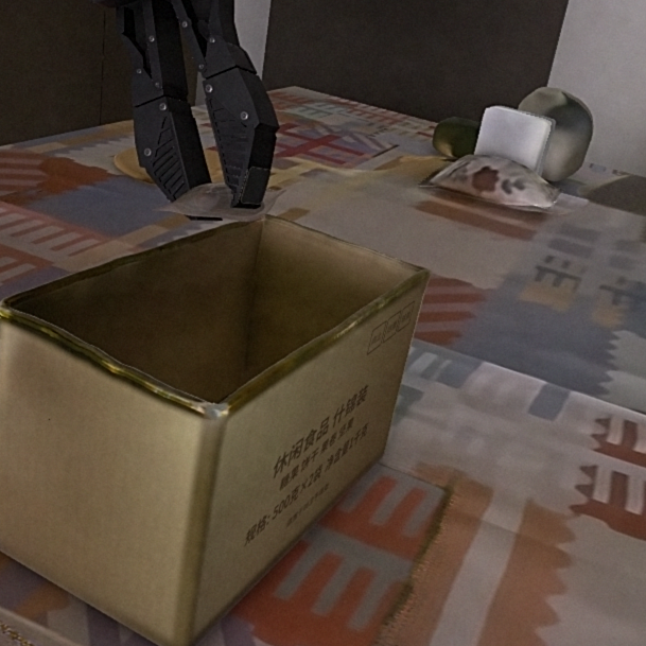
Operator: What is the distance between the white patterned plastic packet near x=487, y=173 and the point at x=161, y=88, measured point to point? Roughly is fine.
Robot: 86 centimetres
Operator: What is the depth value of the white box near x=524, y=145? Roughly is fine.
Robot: 128 centimetres
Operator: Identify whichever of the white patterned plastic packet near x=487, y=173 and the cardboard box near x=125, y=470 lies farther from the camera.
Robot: the white patterned plastic packet
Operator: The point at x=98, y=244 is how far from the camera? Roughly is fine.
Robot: 89 centimetres
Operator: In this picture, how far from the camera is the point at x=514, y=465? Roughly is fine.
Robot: 63 centimetres
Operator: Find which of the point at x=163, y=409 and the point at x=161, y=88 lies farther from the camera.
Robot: the point at x=161, y=88
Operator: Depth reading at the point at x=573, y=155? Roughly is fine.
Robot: 141 centimetres
